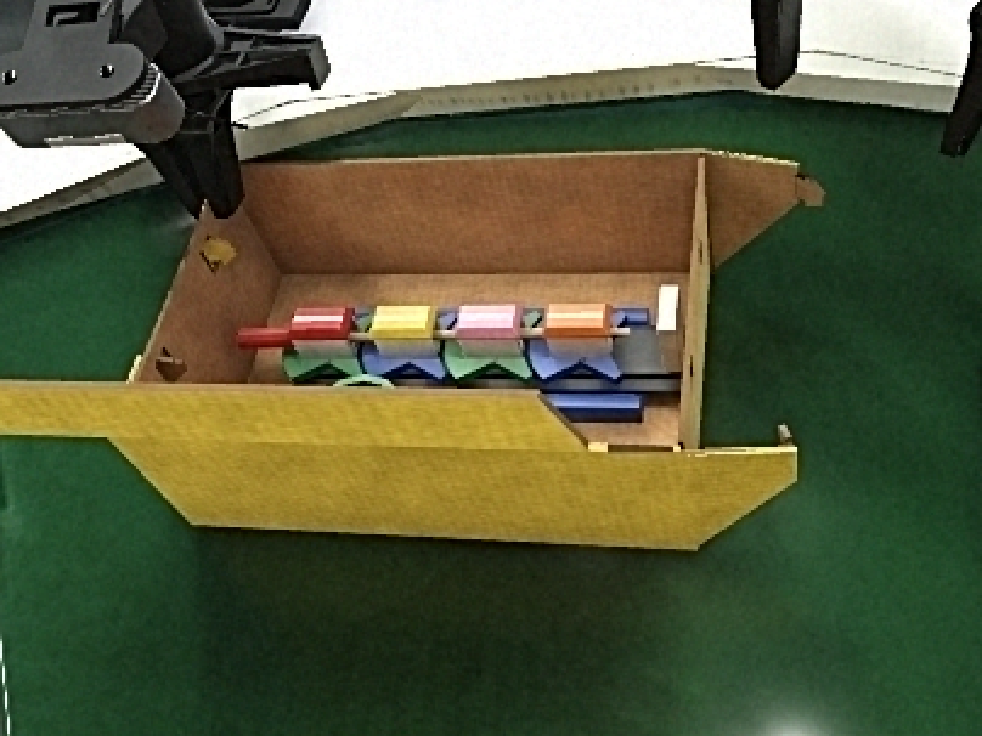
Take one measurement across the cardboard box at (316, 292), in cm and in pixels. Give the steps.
Actual size ≈ 19.1 cm
Endpoints: (305, 529), (323, 160)
Size in pixels = √((323 - 305)² + (529 - 160)²) = 369 px
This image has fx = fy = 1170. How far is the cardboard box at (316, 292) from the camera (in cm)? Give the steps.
Distance = focal length × actual size / size in pixels = 1170 × 19.1 / 369 = 60.6 cm
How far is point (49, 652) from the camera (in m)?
0.58
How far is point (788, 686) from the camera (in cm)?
49.6
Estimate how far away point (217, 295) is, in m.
0.62
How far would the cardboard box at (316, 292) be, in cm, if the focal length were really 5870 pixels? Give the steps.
Distance = focal length × actual size / size in pixels = 5870 × 19.1 / 369 = 303.8 cm
